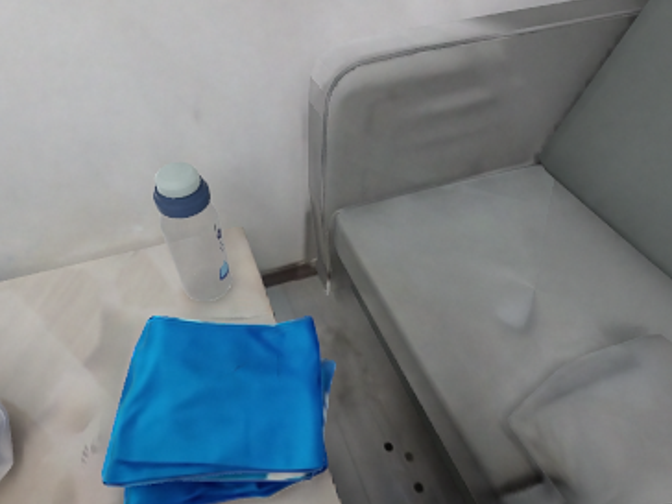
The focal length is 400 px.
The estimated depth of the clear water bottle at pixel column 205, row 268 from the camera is 57.3 cm.
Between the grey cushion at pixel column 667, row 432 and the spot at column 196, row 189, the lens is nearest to the spot at column 196, row 189.
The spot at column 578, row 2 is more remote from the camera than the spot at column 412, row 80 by 13.3 cm.
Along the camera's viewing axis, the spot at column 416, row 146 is 90.3 cm out.
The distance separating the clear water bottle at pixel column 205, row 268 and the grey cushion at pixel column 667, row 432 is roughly 67.5 cm.
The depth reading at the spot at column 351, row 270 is 90.1 cm.
